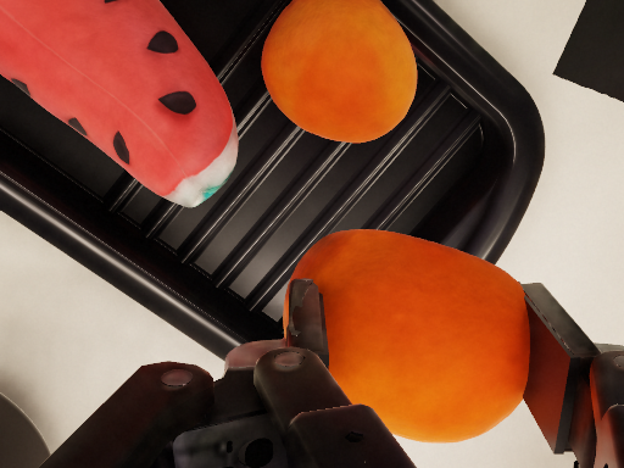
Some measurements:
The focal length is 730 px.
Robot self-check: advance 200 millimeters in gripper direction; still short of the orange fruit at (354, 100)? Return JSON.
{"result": false}
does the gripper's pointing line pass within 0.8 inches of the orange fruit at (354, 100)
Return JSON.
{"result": false}
